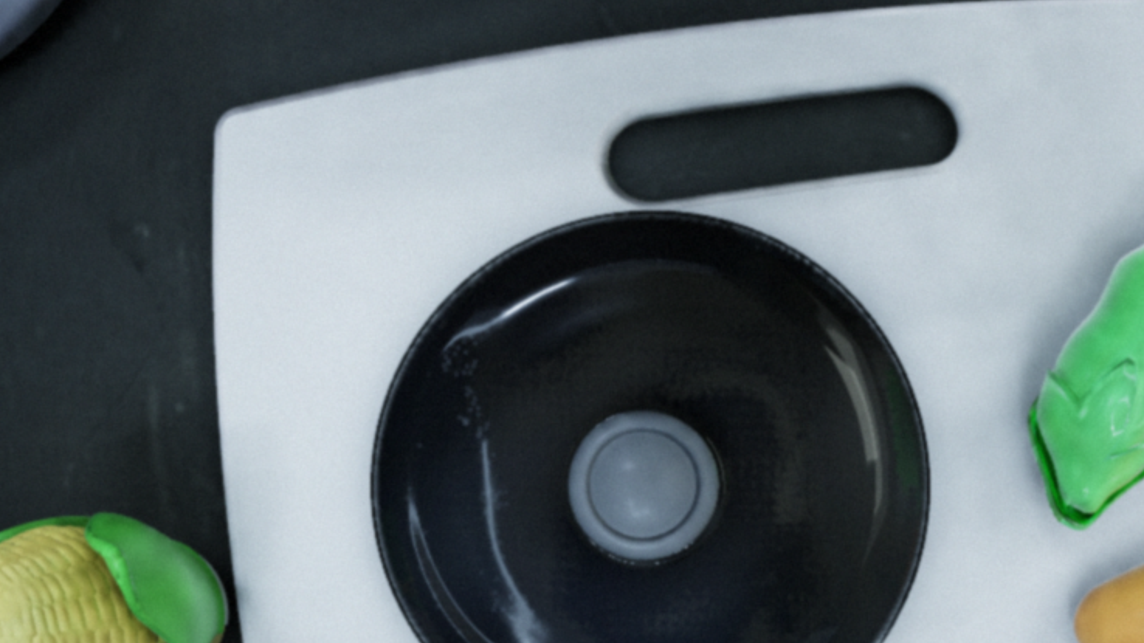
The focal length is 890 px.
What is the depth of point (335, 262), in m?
0.195
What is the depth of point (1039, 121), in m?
0.199
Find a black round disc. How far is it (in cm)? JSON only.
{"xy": [639, 471], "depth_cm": 15.6}
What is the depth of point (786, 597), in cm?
16.5
